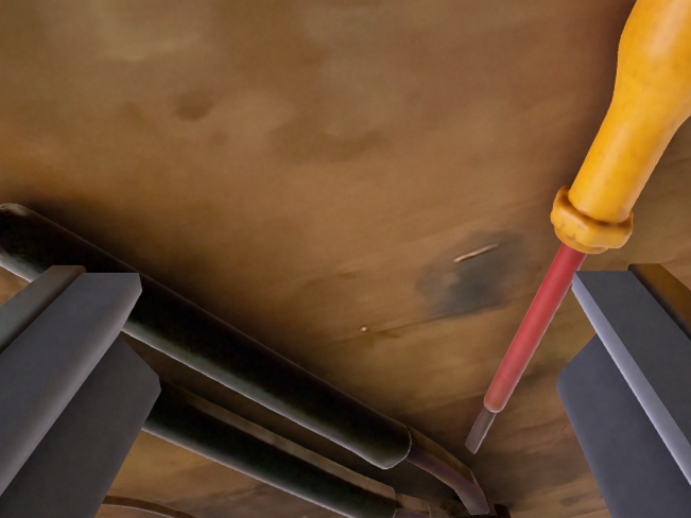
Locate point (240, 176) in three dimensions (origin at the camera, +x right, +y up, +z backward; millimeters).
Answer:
(-30, 24, -180)

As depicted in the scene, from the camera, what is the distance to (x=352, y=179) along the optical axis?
18.4cm

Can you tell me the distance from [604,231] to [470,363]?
8.6 cm

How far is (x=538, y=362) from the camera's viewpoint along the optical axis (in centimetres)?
24.4

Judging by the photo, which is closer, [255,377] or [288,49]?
[288,49]

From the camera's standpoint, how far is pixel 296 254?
19.9 cm

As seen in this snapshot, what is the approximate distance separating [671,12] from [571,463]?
222mm

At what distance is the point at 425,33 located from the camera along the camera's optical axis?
0.16m

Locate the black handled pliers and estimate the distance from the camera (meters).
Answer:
(274,375), 0.211 meters

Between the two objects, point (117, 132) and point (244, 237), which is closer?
point (117, 132)

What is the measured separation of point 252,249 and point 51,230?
2.22 inches

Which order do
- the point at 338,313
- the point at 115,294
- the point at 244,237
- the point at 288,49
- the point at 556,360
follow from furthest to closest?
the point at 556,360, the point at 338,313, the point at 244,237, the point at 288,49, the point at 115,294

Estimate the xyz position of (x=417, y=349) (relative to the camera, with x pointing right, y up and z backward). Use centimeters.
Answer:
(2.8, -3.5, -23.2)

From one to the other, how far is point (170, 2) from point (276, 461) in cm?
16.6

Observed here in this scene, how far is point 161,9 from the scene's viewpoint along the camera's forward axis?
151 millimetres

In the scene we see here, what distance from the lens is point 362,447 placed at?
23.7 centimetres

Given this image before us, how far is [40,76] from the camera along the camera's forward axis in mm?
158

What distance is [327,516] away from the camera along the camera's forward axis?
0.972 feet
